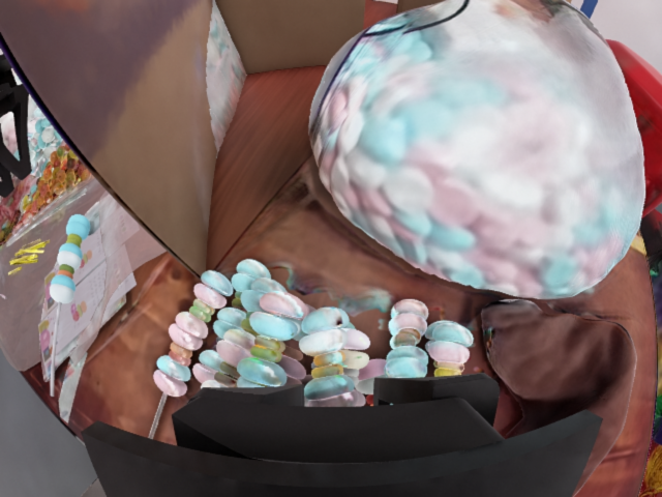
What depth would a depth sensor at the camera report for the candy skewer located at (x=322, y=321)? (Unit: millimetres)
142 mm
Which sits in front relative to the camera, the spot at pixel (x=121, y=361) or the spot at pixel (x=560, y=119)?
the spot at pixel (x=560, y=119)
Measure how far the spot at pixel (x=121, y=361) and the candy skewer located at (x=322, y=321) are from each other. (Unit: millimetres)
185 mm
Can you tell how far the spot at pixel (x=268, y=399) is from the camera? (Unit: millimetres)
66 mm
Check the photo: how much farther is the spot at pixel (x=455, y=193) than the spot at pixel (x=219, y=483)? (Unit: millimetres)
108 mm
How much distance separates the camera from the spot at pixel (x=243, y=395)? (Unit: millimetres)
62 mm
